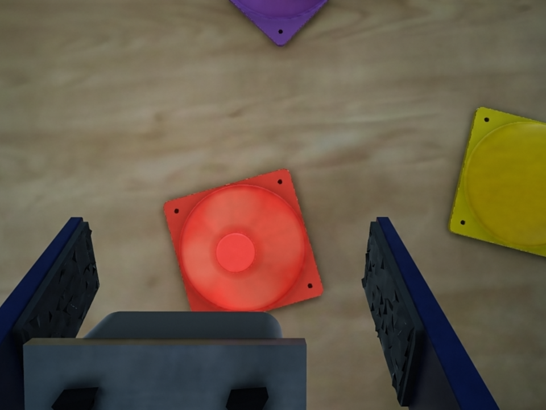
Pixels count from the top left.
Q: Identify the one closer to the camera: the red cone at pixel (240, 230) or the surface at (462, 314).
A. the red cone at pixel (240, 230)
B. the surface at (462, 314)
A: A.
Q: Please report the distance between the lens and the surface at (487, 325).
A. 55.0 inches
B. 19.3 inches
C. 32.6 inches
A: B.
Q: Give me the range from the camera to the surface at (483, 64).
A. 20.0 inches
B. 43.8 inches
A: A.
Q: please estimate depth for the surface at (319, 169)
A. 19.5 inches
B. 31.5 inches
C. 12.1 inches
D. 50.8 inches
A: A.
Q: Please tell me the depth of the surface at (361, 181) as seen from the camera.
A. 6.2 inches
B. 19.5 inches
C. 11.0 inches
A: B.
